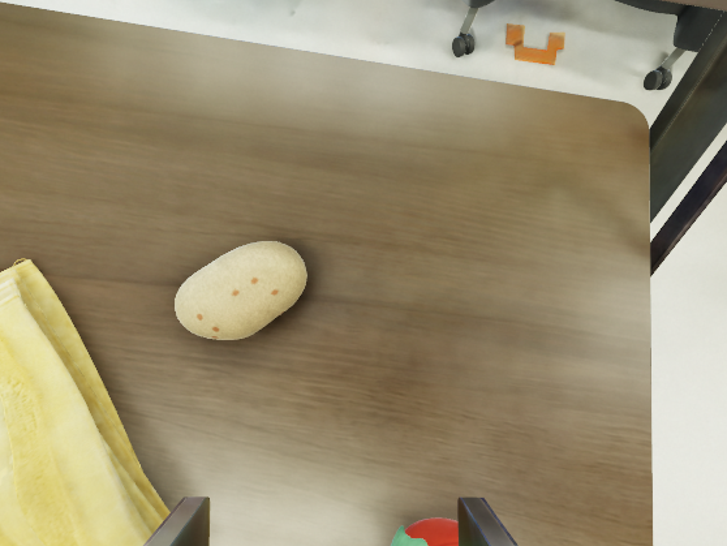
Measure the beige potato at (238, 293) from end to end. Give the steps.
Real span ≈ 6.1 cm
Edge pixels: (187, 328), (298, 254)
Span in pixels = √((298 - 187)² + (328 - 254)²) = 133 px
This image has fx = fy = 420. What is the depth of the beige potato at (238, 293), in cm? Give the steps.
Distance from the camera = focal length × real span / span in pixels = 420 × 6.1 / 133 = 19.3 cm
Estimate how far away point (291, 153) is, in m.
0.243
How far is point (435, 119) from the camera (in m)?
0.251
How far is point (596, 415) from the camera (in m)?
0.216
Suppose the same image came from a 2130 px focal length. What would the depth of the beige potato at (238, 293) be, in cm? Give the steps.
Distance from the camera = focal length × real span / span in pixels = 2130 × 6.1 / 133 = 97.7 cm
